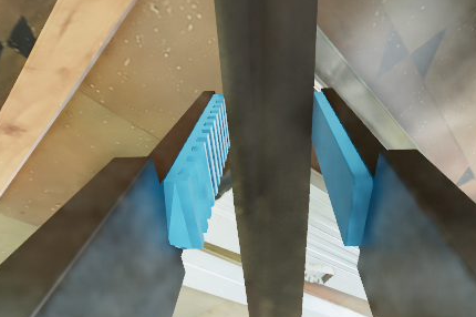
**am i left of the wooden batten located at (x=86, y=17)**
no

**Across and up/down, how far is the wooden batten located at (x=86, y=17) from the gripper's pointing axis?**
0.155 m left and 0.020 m up

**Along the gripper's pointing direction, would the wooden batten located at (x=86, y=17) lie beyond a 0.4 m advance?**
no

